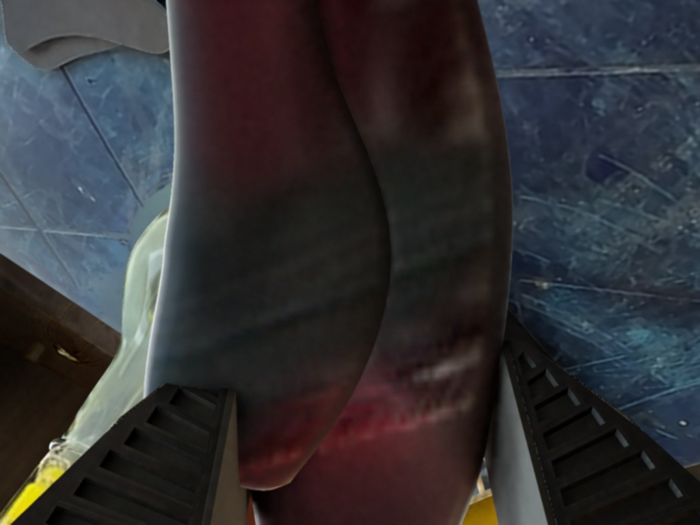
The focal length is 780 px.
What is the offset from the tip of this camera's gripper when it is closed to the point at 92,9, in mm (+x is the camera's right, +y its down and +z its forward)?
(-138, -155, 275)

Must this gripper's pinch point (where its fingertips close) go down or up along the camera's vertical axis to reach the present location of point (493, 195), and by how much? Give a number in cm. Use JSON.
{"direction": "up", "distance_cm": 3.2}

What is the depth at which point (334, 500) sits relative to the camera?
124 millimetres

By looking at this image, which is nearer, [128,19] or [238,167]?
[238,167]

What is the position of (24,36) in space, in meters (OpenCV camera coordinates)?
(-0.186, -0.129, 0.446)

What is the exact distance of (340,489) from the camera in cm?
12.4

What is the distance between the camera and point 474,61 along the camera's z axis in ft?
0.356

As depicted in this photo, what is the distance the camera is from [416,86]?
0.107m

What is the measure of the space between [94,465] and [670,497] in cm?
7.6

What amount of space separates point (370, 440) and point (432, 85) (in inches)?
2.15

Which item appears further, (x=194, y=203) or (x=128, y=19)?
(x=128, y=19)

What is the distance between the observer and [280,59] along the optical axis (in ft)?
0.337

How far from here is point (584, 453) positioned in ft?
0.353

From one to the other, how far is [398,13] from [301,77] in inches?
0.61

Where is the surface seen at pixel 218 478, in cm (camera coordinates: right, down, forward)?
(-1.7, 2.8, 10.3)

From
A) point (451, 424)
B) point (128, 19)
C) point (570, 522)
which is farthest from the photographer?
point (128, 19)

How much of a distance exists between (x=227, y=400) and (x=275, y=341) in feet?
0.037

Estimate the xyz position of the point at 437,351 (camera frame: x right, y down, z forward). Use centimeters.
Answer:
(1.3, 1.3, 11.8)

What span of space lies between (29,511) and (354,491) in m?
0.049

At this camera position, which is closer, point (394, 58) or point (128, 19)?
point (394, 58)

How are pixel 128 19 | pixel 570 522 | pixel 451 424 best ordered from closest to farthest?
pixel 570 522 < pixel 451 424 < pixel 128 19

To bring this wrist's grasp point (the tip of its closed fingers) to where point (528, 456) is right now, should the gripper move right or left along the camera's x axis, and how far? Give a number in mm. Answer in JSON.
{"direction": "right", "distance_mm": 21}

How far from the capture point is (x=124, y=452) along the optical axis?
0.106 m

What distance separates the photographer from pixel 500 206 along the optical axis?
11.4cm

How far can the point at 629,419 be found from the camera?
11.2 cm

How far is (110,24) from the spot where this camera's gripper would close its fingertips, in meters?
0.339

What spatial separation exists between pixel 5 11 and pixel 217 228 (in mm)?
398
